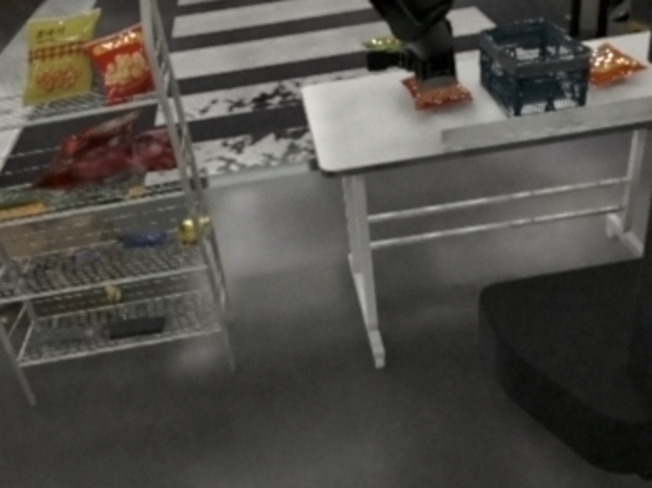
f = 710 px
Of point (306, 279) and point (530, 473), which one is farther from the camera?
Point (306, 279).
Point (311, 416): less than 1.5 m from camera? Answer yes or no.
No.
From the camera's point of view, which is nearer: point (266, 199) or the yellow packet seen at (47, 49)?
The yellow packet seen at (47, 49).
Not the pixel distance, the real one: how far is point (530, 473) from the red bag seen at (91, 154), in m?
Approximately 1.50 m.
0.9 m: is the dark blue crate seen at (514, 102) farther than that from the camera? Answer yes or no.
Yes.
